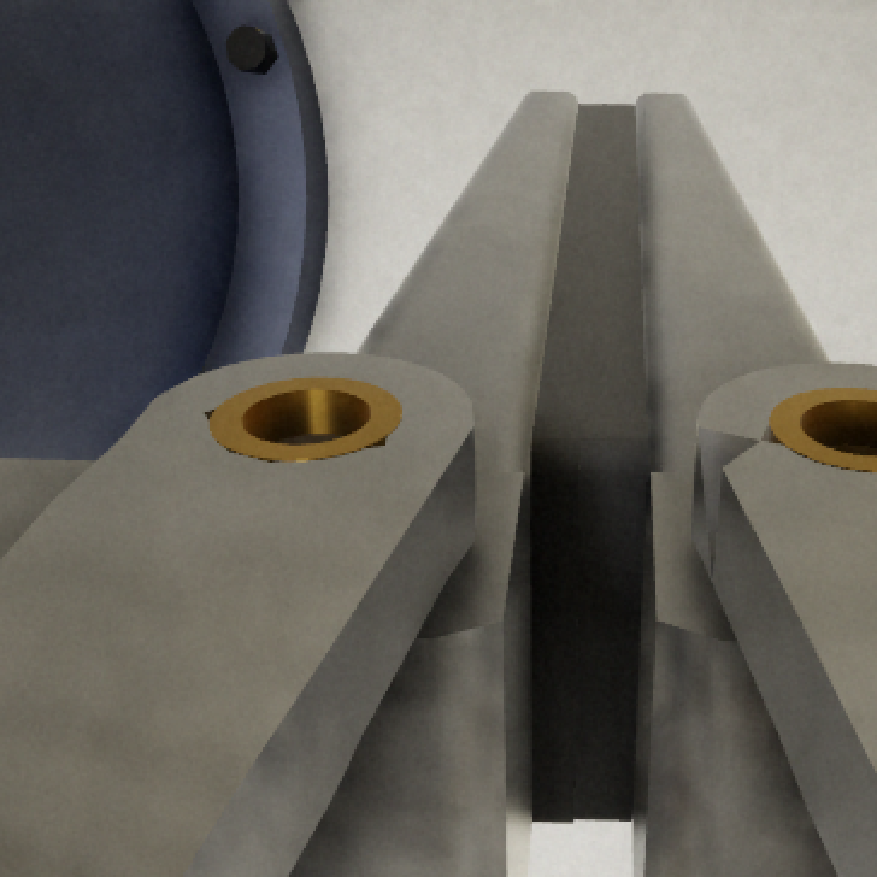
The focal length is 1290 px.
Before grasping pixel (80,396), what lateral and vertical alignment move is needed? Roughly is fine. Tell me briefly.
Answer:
11 centimeters to the left and 8 centimeters down, roughly.
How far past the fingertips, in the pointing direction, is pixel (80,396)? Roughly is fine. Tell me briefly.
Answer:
13 centimeters more.
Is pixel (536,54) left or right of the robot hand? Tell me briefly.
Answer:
I'd say left.
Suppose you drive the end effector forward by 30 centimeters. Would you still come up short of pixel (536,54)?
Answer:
No
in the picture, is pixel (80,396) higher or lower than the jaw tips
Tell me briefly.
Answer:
In the picture, pixel (80,396) appears lower than the jaw tips.
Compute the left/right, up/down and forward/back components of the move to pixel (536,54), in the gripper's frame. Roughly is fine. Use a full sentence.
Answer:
Move the gripper 2 centimeters to the left, 2 centimeters down and 19 centimeters forward.
